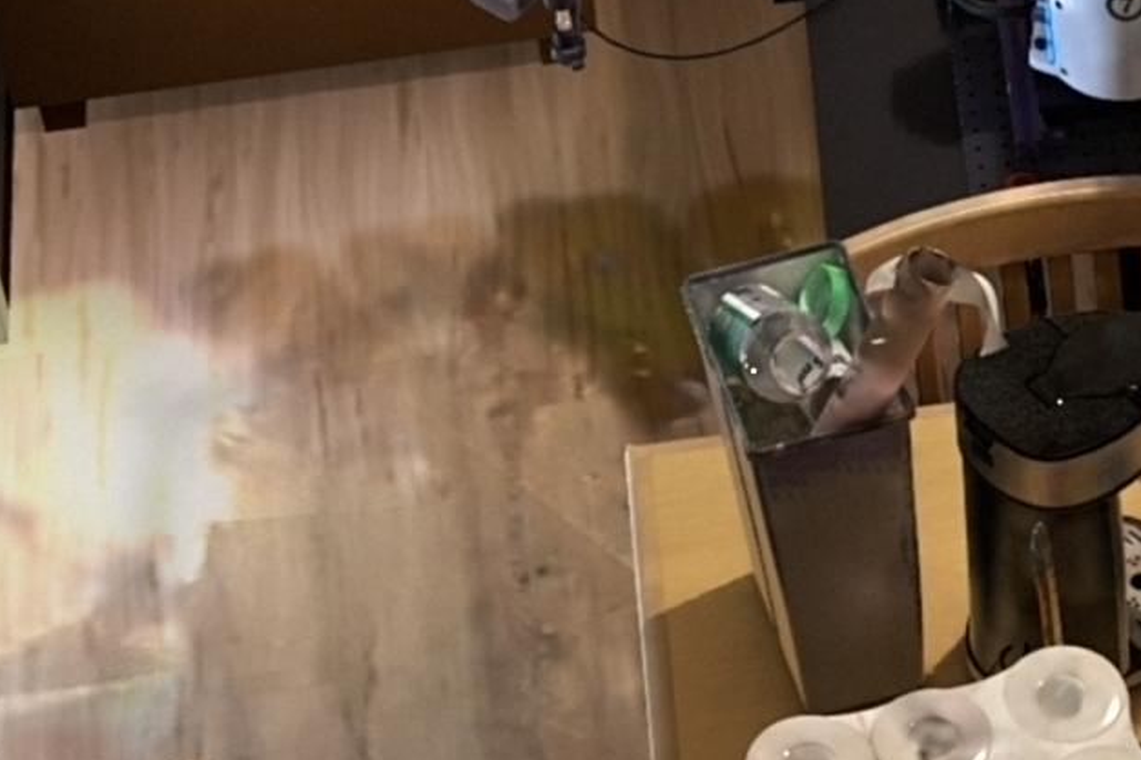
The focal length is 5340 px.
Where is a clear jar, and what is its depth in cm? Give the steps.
Position in the image: (757, 330)
Opposite edges: (743, 382), (796, 304)
Apparent size = sqrt((796 - 743)**2 + (382 - 304)**2) = 94 px
Physical size ~ 7.8 cm
Distance from the camera = focal length * physical size / apparent size = 5340 * 7.8 / 94 = 443.1 cm
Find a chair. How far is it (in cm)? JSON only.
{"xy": [1134, 212], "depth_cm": 495.4}
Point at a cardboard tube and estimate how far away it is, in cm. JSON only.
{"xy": [870, 374], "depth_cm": 437.6}
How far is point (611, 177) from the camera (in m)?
6.28
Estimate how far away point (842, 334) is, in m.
4.62
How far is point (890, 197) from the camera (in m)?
5.10
